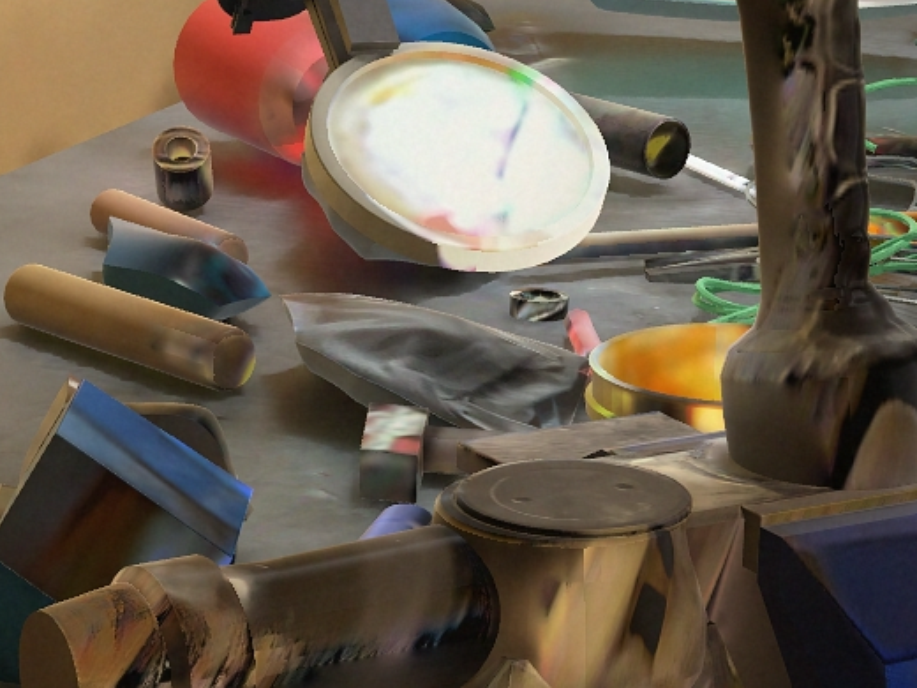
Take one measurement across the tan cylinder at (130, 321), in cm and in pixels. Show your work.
Physical size ~ 2.9 cm
Edges: (119, 357), (139, 296)
Size in the image = sqrt((139 - 119)**2 + (357 - 296)**2) = 64 px
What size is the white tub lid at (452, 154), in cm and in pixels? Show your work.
Physical size ~ 11.0 cm
Edges: (309, 114), (604, 198)
Size in the image = sqrt((604 - 309)**2 + (198 - 114)**2) = 307 px
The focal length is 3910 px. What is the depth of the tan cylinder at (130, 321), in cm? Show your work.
Depth = focal length * physical size / size in the image = 3910 * 2.9 / 64 = 177.2 cm
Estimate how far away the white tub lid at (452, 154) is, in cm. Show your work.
Depth = focal length * physical size / size in the image = 3910 * 11.0 / 307 = 140.1 cm
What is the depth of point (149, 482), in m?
1.340
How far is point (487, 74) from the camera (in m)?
1.435
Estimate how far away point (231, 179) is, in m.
2.133
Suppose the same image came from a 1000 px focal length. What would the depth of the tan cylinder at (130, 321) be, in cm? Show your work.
Depth = focal length * physical size / size in the image = 1000 * 2.9 / 64 = 45.3 cm
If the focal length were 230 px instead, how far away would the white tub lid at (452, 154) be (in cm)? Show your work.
Depth = focal length * physical size / size in the image = 230 * 11.0 / 307 = 8.2 cm
